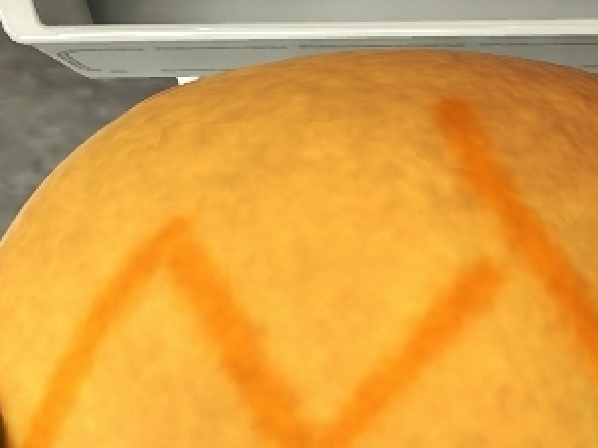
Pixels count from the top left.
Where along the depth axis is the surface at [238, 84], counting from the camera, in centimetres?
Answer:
10.9 centimeters
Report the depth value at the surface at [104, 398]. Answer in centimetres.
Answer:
9.9 centimeters
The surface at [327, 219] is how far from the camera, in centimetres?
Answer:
9.6 centimeters
